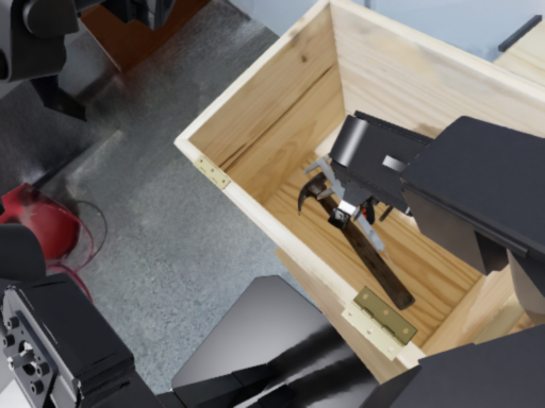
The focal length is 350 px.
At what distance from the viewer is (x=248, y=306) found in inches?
52.28

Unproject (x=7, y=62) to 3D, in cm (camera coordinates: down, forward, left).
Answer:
(-13.8, 34.4, 25.8)

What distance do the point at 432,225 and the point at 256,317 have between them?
108.7cm

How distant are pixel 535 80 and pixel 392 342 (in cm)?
69.9

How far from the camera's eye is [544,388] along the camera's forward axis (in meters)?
0.189

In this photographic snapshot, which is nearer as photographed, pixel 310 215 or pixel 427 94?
pixel 427 94

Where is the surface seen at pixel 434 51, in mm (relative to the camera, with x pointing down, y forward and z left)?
(-200, 463, -213)

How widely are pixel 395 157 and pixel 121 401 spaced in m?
0.335

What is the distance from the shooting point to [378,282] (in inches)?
26.10

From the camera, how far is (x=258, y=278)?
1.356 metres

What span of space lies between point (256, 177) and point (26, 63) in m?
0.424

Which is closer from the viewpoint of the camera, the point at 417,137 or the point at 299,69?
the point at 417,137

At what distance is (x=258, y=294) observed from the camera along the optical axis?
1335 millimetres

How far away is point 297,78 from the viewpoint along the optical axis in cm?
60.3

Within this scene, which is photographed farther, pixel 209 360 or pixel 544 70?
pixel 209 360

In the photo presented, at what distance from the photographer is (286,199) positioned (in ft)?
2.587

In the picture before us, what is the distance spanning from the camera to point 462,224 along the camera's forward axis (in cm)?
26.6
